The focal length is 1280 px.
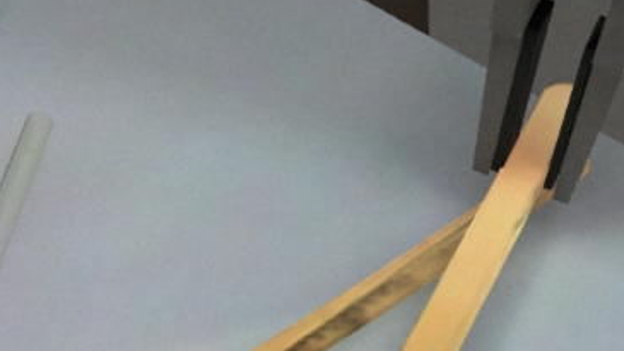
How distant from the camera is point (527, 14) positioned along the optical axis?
10.54 inches

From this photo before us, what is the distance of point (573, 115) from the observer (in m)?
0.28

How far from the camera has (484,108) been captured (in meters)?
0.29

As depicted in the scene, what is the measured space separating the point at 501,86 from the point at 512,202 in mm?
28

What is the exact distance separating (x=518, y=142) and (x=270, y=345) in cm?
7.7

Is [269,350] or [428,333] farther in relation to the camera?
[269,350]

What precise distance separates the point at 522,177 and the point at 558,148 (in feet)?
0.04

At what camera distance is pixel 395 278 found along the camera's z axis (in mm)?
302

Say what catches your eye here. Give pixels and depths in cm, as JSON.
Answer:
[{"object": "stick", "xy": [537, 137], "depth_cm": 30.9}]

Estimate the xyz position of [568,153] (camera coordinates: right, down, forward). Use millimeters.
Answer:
(58, -5, 290)

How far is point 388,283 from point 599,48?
0.250 feet

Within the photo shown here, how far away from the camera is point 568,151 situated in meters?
0.29

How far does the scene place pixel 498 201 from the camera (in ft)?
0.97

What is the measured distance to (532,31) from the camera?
272mm

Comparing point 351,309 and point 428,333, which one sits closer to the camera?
point 428,333

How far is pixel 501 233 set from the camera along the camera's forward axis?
0.29 meters

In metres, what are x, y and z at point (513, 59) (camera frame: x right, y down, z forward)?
(0.044, -0.025, 0.278)
